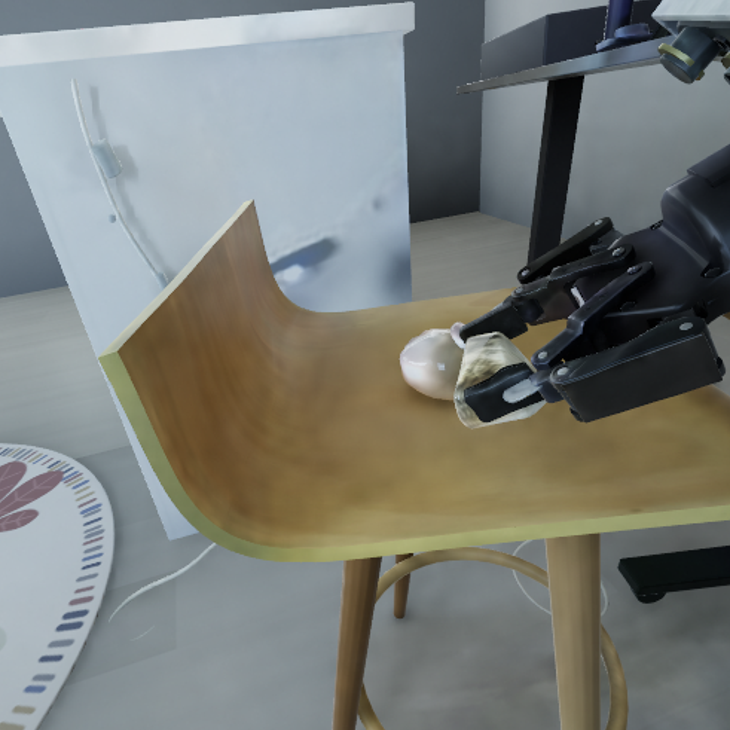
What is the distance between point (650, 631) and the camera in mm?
785

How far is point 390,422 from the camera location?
0.36 meters

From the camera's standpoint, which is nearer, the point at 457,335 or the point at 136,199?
the point at 457,335

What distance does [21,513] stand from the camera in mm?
1145

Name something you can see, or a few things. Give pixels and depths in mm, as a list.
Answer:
- wooden chair (327, 464): 312 mm

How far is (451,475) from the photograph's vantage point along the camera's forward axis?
290 mm

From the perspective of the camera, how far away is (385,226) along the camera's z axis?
3.006 ft

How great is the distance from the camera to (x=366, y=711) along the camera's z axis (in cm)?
51.8

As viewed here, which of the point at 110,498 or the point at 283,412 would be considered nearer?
the point at 283,412

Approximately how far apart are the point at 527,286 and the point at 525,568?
0.52m

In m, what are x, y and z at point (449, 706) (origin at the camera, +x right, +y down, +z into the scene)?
(0.127, 0.515, 0.697)

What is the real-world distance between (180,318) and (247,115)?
63.9cm

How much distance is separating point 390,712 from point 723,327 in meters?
1.72

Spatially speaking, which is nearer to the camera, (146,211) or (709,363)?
(709,363)

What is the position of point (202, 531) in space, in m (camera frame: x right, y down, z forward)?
(-0.084, 0.087, 0.241)

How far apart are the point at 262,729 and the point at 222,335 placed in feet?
2.22

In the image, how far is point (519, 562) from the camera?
0.68 m

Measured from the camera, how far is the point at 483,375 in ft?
0.87
